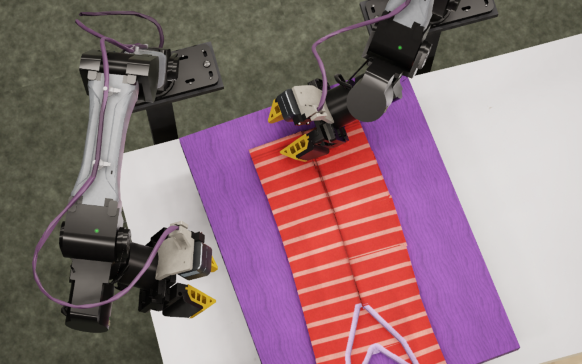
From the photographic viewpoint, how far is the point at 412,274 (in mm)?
2364

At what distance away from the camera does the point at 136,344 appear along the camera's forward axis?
3.091 meters

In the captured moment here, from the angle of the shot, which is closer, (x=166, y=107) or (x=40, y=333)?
(x=166, y=107)

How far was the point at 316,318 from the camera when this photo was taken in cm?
233.9

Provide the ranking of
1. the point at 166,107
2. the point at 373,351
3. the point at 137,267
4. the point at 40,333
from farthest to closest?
1. the point at 40,333
2. the point at 166,107
3. the point at 373,351
4. the point at 137,267

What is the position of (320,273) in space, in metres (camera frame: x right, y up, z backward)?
(0.044, -0.134, -2.356)

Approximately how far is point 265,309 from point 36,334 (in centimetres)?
87.7

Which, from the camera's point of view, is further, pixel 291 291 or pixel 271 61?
pixel 271 61

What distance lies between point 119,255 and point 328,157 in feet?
1.535

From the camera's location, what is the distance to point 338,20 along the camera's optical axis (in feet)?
10.790

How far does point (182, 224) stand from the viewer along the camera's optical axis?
209.0cm

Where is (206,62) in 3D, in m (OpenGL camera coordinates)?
(-0.134, 0.190, -2.555)

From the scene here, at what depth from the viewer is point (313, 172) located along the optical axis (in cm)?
240.2

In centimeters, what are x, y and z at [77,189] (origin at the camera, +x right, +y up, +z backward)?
(-27.1, -1.0, -204.4)

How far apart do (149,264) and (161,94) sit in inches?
22.24

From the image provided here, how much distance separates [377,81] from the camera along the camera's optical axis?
87.92 inches

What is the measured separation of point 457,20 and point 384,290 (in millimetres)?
500

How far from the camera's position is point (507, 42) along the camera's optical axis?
10.757 feet

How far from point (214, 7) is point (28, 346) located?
2.570 ft

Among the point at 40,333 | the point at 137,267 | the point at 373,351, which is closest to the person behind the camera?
the point at 137,267

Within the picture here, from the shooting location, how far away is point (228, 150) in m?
2.420

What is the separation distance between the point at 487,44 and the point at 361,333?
1.105m
